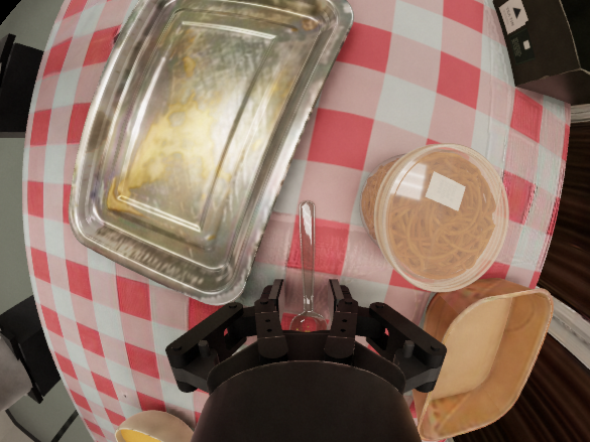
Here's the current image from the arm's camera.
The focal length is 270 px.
fingertip-to-point (248, 304) lateral offset: Left by 0.048 meters
wrist frame vert delta from the tool axis to the silver metal tray seen at (213, 137): Up by 0.118 meters
point (559, 163) side relative to gripper (left/right): Right
camera depth of the silver metal tray seen at (213, 137): 0.172 meters
the silver metal tray seen at (213, 137) L-R distance from jaws: Left by 0.068 meters
